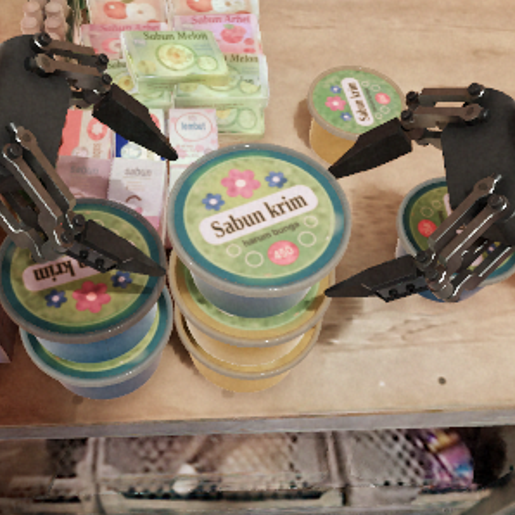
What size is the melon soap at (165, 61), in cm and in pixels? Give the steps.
Physical size ≈ 9.5 cm
Edges: (126, 63), (224, 60)
Size in pixels = sqrt((224 - 126)^2 + (63 - 60)^2) = 98 px
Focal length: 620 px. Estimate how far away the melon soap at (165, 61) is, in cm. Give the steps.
Depth = focal length * physical size / size in pixels = 620 * 9.5 / 98 = 60.1 cm
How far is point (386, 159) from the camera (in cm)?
39.8
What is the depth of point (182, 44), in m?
0.608
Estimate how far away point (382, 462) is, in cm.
116.8
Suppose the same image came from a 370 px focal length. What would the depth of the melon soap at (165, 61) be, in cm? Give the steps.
Depth = focal length * physical size / size in pixels = 370 * 9.5 / 98 = 35.9 cm
